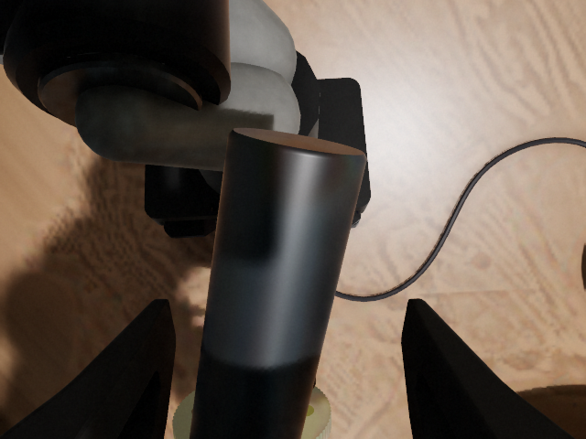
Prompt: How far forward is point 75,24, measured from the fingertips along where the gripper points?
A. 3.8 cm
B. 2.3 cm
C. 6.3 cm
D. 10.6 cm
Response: A.

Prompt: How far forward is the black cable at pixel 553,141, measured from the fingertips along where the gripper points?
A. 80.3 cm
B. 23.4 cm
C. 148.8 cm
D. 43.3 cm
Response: B.

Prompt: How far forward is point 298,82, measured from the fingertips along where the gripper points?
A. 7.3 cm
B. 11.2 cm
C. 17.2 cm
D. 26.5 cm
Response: B.

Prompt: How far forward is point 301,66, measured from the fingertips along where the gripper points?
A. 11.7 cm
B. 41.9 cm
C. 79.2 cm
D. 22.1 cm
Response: A.

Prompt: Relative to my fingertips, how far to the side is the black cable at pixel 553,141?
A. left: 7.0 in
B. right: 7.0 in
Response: B.

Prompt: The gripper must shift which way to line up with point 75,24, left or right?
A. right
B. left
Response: B.

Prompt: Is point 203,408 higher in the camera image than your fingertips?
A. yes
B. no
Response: B.

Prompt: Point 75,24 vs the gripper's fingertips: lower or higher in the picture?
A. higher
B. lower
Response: A.

